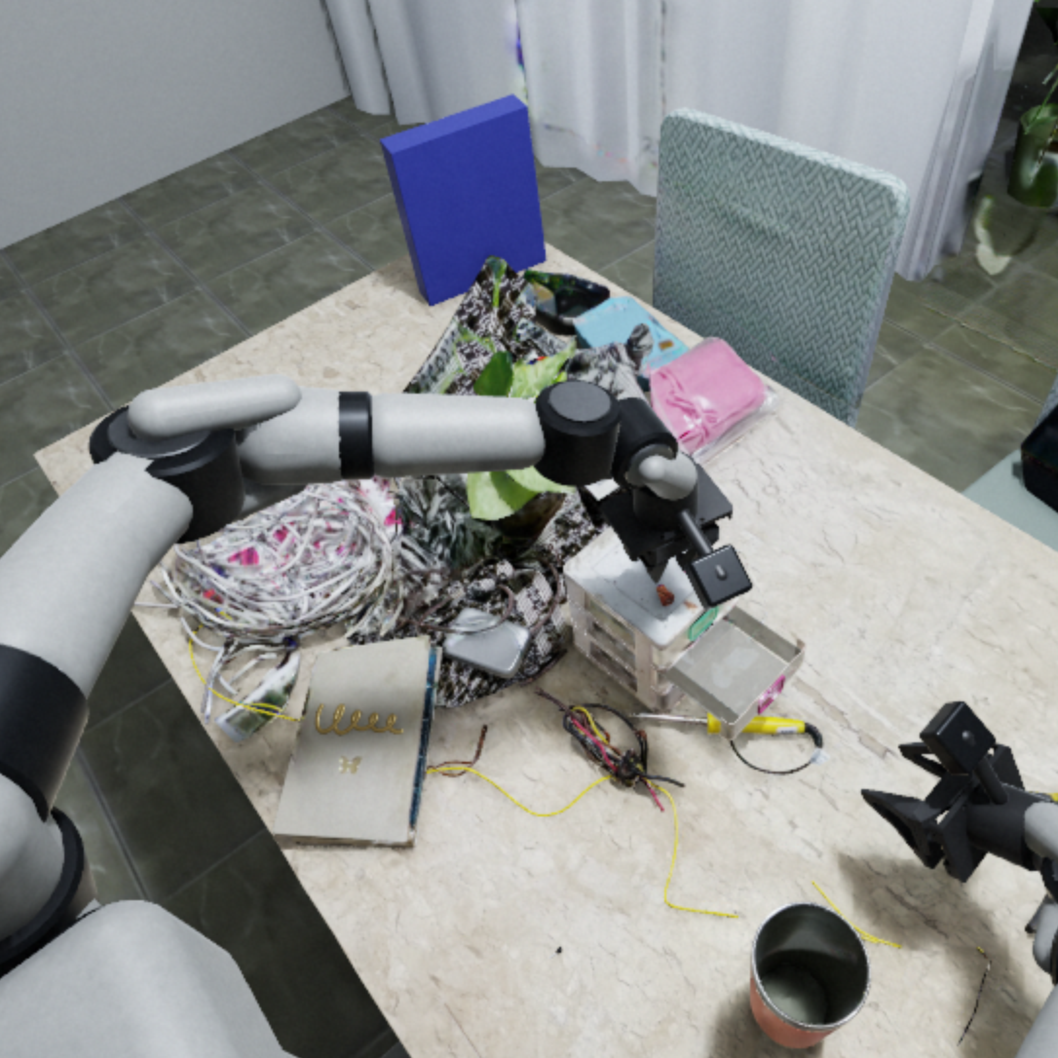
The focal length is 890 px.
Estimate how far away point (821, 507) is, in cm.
113.8
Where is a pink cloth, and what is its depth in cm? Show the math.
Position in the image: (686, 388)
Endpoints: (681, 356), (741, 438)
Size in pixels = sqrt((741 - 681)^2 + (438 - 356)^2) = 102 px
Real size ≈ 14.4 cm
Depth = focal length * real size / size in pixels = 890 * 14.4 / 102 = 125.6 cm
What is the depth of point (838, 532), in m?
1.11
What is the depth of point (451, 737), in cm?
99.0
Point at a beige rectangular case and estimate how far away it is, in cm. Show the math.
Position in the image: (347, 780)
Endpoints: (343, 845), (371, 643)
Size in pixels = sqrt((371 - 343)^2 + (845 - 643)^2) = 204 px
Real size ≈ 21.3 cm
Depth = focal length * real size / size in pixels = 890 * 21.3 / 204 = 92.9 cm
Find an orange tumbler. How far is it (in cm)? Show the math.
Position in the image: (817, 982)
Endpoints: (810, 902), (810, 1046)
Size in pixels = 1046 - 902 = 144 px
Real size ≈ 12.0 cm
Depth = focal length * real size / size in pixels = 890 * 12.0 / 144 = 74.2 cm
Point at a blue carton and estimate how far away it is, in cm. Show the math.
Position in the image: (478, 215)
Endpoints: (451, 115), (488, 257)
Size in pixels = sqrt((488 - 451)^2 + (257 - 115)^2) = 147 px
Real size ≈ 22.5 cm
Depth = focal length * real size / size in pixels = 890 * 22.5 / 147 = 136.2 cm
